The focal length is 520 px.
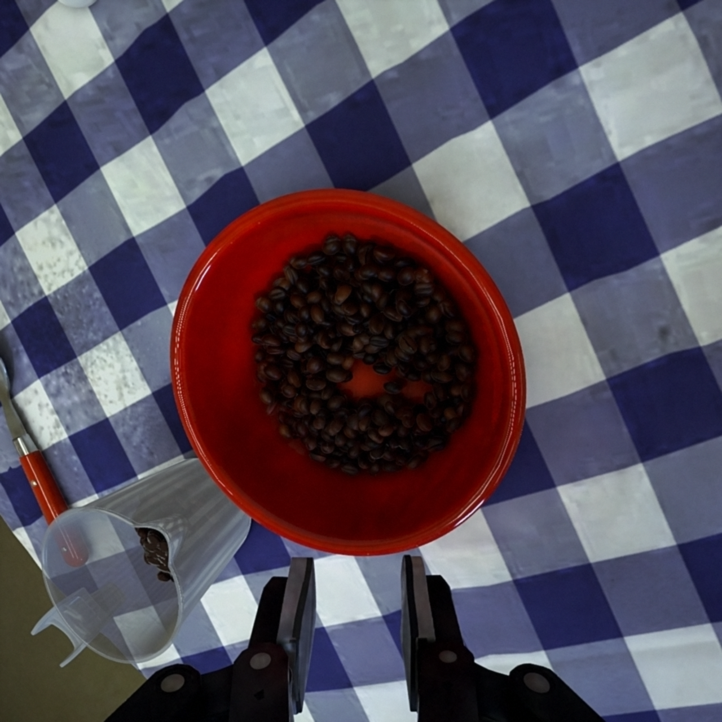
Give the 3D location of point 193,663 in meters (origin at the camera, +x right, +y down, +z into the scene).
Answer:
(-0.117, 0.211, 0.363)

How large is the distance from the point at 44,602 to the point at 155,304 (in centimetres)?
165.8

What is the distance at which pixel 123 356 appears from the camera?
1.072 ft

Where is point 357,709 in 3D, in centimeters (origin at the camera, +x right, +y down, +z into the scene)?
(-0.2, 21.9, 32.8)

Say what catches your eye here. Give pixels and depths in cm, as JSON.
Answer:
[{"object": "clear measuring cup", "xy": [110, 593], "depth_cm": 28.8}]

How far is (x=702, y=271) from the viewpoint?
22.3 cm

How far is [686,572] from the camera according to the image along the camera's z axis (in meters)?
0.25

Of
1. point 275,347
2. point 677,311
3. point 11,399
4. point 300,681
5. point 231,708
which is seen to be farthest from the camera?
point 11,399

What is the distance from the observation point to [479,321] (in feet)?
0.76

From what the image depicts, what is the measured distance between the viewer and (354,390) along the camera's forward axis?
0.907 feet

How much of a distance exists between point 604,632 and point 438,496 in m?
0.12

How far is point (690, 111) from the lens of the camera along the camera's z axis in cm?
21.3

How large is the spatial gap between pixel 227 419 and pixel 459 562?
5.83 inches

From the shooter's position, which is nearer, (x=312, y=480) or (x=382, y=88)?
(x=382, y=88)

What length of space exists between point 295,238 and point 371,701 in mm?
282

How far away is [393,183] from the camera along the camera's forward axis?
25.5 cm

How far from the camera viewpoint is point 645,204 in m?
0.22

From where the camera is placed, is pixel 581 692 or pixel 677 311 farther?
pixel 581 692
